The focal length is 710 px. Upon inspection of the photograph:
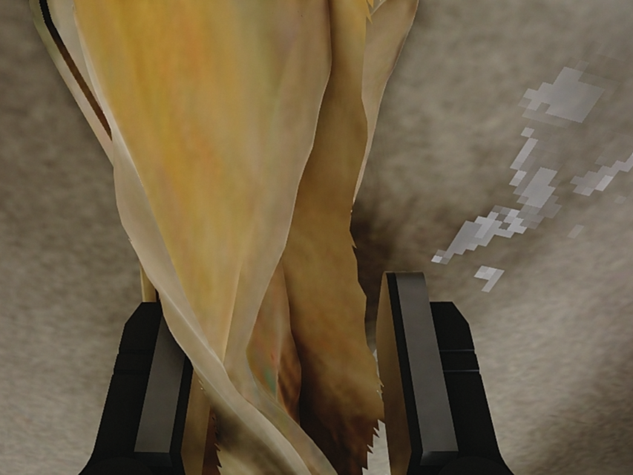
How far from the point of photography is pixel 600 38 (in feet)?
0.420

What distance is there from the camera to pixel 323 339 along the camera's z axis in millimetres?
109

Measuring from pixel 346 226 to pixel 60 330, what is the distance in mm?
122

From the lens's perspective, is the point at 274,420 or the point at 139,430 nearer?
the point at 274,420

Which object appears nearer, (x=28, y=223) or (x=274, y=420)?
(x=274, y=420)

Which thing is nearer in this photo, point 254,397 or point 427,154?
point 254,397

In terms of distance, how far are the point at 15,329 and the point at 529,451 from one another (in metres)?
0.159

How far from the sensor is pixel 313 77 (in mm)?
68

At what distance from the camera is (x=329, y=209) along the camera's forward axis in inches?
3.39

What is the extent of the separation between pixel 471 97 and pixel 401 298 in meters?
0.043

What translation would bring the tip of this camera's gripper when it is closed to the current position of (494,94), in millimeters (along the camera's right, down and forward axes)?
(37, -44, 6)

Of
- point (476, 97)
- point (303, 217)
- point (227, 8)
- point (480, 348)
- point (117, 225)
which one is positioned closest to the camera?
point (227, 8)

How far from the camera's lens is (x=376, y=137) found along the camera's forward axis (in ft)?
0.465

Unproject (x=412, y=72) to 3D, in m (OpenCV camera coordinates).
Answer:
(0.018, -0.030, 0.132)

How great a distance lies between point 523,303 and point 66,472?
0.516ft

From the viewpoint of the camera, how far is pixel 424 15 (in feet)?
0.406

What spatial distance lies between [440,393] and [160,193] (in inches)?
2.53

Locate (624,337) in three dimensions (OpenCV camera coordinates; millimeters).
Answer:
(81, 26, 189)

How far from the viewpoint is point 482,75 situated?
0.133 m

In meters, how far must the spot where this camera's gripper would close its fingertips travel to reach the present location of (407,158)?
0.043

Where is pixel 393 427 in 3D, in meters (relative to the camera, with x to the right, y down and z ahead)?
(0.013, 0.031, 0.118)

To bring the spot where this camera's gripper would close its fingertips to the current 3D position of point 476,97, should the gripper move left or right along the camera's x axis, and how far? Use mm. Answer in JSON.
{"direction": "right", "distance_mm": 34}

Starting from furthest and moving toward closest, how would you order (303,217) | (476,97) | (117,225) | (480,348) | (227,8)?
(480,348) > (117,225) > (476,97) > (303,217) > (227,8)

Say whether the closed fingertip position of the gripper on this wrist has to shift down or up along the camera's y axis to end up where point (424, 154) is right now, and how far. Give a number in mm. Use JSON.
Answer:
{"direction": "up", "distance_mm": 34}

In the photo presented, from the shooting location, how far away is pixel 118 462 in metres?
0.097

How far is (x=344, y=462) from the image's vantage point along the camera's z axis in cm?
13.2

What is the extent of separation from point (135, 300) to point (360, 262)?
0.056 metres
